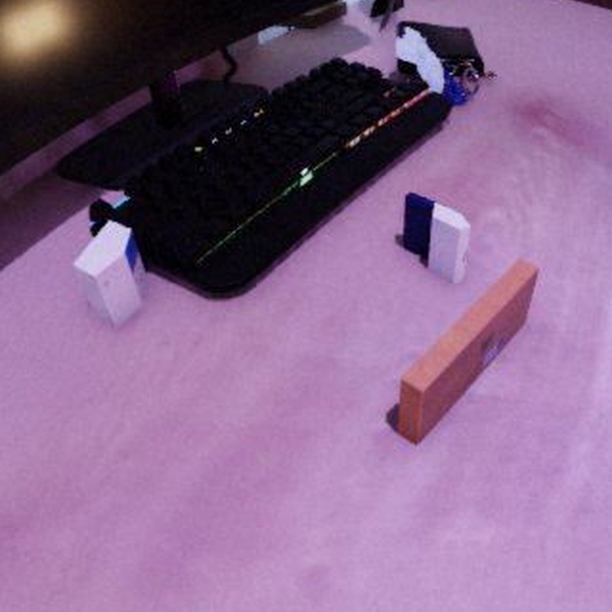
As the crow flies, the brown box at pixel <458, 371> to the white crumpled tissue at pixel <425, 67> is 43.4 cm.
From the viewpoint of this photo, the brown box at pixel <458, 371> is 29.9 cm away.
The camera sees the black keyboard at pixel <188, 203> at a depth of 44.0 cm.
